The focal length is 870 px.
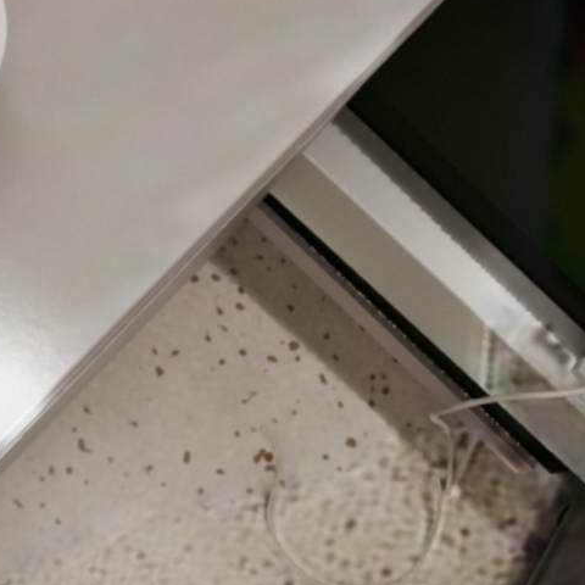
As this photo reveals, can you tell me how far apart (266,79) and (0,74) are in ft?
0.46

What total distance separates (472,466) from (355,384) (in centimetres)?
22.9

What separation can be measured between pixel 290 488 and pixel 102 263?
0.90 m

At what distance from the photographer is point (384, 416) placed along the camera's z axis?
1340 mm

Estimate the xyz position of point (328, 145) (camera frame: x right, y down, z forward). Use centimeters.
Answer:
(4.0, -16.3, 96.1)

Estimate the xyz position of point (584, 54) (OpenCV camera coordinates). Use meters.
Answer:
(0.237, -0.193, 0.706)

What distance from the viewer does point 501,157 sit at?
841 mm

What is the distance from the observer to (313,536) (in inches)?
48.91

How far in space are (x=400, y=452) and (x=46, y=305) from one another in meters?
1.01

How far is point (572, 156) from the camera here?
0.79 m

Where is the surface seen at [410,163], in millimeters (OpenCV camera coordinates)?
(136, -149, 1007)

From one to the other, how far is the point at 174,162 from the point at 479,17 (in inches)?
16.27

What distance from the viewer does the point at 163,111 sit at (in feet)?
1.45

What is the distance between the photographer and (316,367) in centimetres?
132.1

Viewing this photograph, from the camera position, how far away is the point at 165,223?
0.42m

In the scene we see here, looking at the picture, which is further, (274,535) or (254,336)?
(254,336)

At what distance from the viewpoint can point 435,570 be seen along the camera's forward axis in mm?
1297

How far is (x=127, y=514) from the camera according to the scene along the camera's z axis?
1156 millimetres

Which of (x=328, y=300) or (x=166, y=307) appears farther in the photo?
(x=328, y=300)

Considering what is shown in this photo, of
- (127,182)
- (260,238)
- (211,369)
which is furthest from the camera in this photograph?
(260,238)

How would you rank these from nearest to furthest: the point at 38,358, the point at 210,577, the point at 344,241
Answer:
the point at 38,358 → the point at 344,241 → the point at 210,577

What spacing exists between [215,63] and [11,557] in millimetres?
835

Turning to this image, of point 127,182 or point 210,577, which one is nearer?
point 127,182
